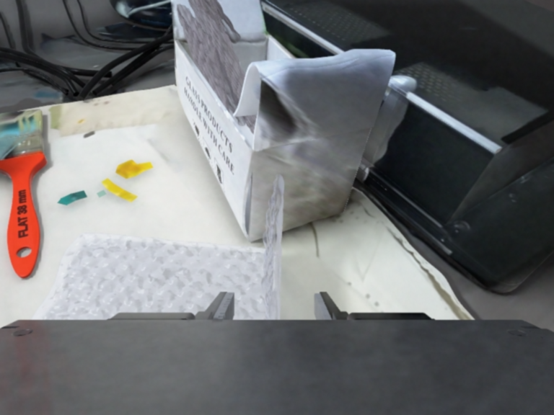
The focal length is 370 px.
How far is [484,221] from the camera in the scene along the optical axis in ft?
1.08

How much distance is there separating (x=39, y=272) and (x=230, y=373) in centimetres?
24.6

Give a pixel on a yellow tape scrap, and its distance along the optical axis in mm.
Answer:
(125, 168), 331 mm

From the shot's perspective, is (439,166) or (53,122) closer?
(439,166)

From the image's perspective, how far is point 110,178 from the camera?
33.0 centimetres

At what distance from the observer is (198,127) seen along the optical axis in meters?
0.32

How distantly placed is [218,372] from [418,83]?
30.4cm

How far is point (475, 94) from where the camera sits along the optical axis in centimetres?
31.1

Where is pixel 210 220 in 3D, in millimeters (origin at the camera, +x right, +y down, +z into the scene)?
(-56, 11, 310)

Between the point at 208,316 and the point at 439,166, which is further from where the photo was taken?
the point at 439,166

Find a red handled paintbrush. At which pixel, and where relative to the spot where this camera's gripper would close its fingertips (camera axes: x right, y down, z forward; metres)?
(31, 158), offset (-0.213, -0.093, 0.129)

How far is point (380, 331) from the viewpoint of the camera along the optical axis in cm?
9.5

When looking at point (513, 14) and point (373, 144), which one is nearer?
point (373, 144)

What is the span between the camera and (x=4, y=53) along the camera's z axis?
1.384ft

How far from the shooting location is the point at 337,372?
0.07m

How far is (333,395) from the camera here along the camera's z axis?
0.210 ft

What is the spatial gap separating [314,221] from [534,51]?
0.31 meters

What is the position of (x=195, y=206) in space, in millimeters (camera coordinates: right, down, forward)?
(-71, -1, 319)

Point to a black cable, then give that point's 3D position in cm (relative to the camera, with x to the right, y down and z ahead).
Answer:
[77, 79], at (-21.9, -14.1, 40.5)

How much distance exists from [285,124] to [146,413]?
0.615 ft
